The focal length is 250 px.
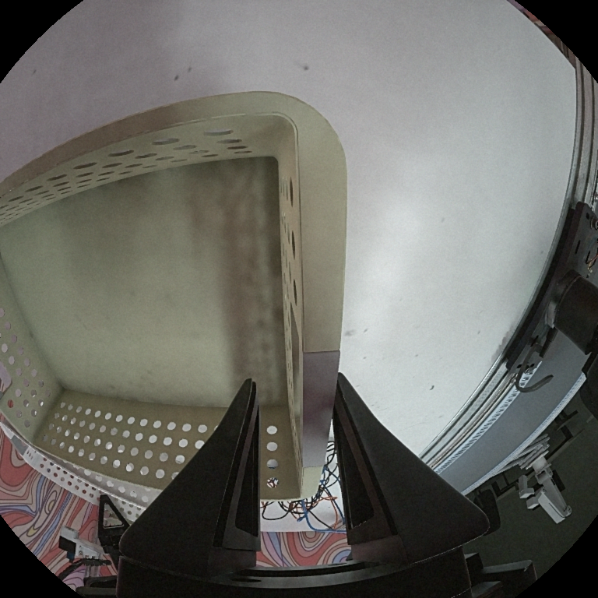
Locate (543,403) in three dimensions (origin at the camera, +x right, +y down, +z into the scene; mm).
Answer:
(521, 223, 326)

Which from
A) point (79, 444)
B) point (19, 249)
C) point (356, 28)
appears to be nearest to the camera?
point (356, 28)

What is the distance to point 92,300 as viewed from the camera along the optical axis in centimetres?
14.5

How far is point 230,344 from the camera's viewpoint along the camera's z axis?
170 mm

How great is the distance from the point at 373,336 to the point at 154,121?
0.176m

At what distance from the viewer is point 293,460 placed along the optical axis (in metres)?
0.161

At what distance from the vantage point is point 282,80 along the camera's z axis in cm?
9.6

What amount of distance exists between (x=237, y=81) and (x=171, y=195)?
0.236 feet

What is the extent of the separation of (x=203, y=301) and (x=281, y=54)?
153 mm

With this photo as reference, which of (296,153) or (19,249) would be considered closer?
(296,153)

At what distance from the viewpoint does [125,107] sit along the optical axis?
0.091 meters

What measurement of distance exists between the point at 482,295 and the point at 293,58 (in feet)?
0.686

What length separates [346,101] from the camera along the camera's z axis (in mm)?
104

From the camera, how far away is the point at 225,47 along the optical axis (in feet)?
0.272

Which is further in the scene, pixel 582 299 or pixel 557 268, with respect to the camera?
pixel 557 268

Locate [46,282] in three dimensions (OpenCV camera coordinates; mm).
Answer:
(-205, -14, 133)

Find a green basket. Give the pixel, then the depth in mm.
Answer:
(241,300), 154 mm

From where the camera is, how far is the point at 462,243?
14.6cm
